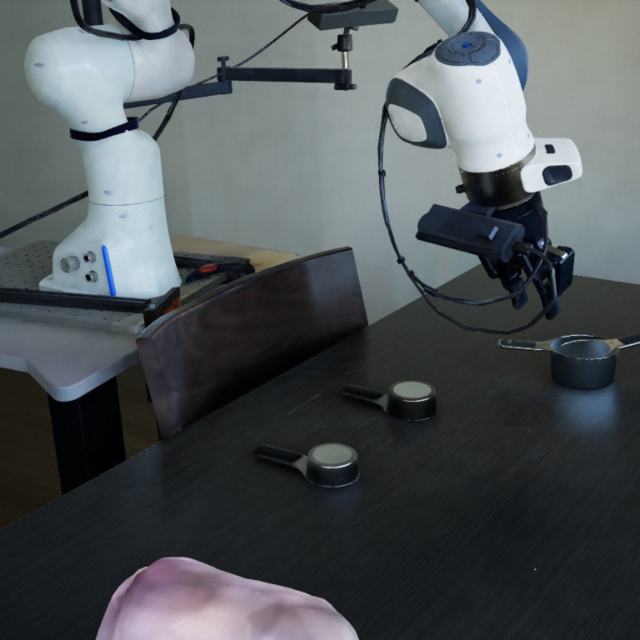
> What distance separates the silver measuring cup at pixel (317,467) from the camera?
1.03 meters.
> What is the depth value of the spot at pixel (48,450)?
2.82 meters.
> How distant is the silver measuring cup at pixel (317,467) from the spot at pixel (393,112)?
0.41 meters.
